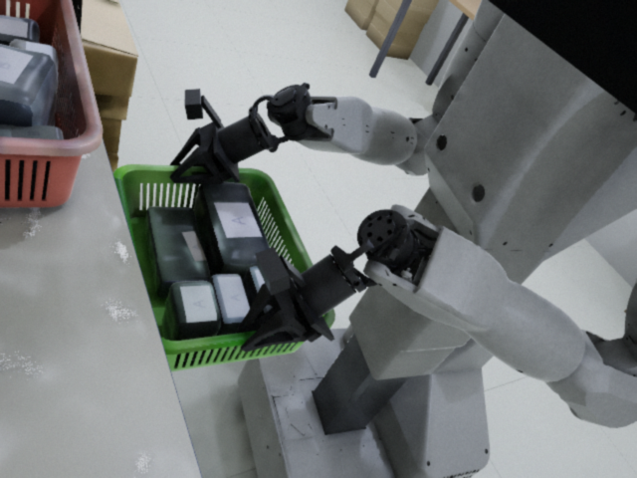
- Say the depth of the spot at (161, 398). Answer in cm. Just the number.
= 41.5
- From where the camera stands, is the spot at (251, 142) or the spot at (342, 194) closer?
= spot at (251, 142)
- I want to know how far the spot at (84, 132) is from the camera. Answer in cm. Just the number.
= 46.4
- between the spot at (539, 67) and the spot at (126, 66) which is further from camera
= spot at (126, 66)
